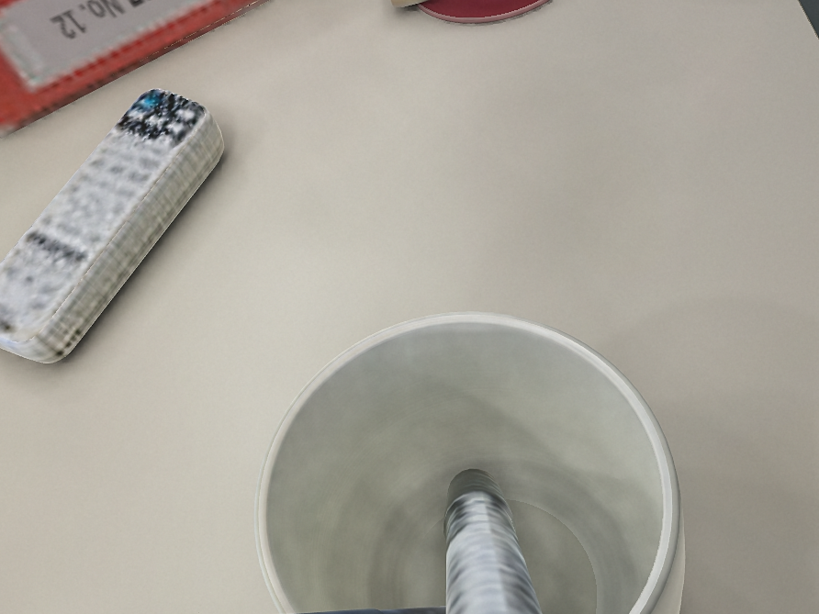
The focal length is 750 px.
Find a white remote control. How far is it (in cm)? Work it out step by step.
Pixel: (34, 284)
Endpoints: (0, 348), (203, 105)
Span in pixels = √((203 - 0)² + (348 - 105)²) = 317 px
Physical span ≈ 13.9 cm
Depth = focal length · physical span / span in pixels = 750 · 13.9 / 317 = 32.9 cm
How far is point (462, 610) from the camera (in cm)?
12.4
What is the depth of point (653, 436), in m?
0.141
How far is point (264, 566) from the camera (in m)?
0.150
